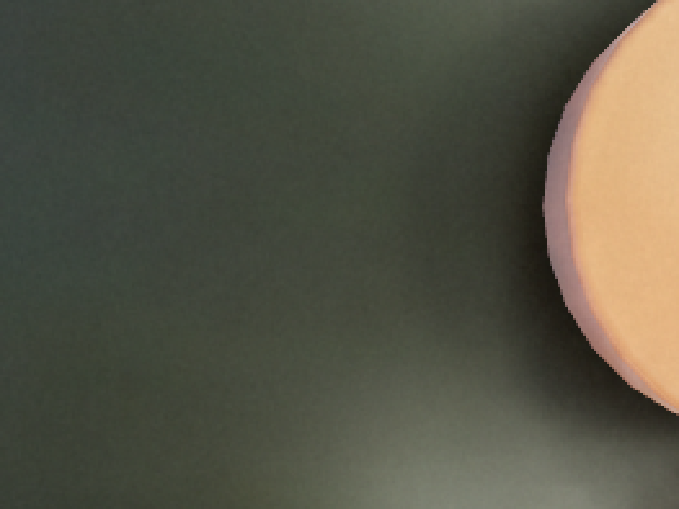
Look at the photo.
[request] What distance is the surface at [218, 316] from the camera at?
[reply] The depth is 0.091 meters.
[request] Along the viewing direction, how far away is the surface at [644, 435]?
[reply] Approximately 0.091 meters.
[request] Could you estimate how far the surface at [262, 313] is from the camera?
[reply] Its depth is about 0.091 meters.
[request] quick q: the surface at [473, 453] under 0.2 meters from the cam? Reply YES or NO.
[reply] YES
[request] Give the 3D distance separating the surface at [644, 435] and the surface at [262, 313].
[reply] I'd say 0.032 meters.
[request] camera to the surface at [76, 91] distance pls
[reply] Roughly 0.092 meters from the viewpoint.
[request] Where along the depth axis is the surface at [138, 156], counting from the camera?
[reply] Roughly 0.092 meters from the viewpoint.
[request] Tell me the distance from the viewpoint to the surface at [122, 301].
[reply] About 0.091 meters.
